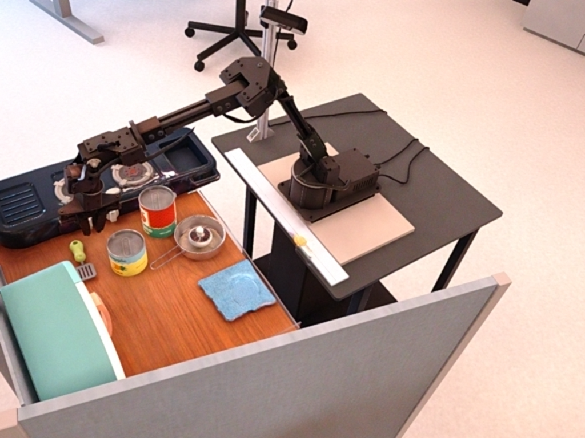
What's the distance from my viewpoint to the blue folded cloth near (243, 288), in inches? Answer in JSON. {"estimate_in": 36.8}
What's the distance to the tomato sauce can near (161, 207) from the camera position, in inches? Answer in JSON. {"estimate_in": 37.9}
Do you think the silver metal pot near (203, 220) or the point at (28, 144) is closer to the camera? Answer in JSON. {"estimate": "silver metal pot near (203, 220)"}
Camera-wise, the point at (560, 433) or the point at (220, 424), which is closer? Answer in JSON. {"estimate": "point at (220, 424)"}
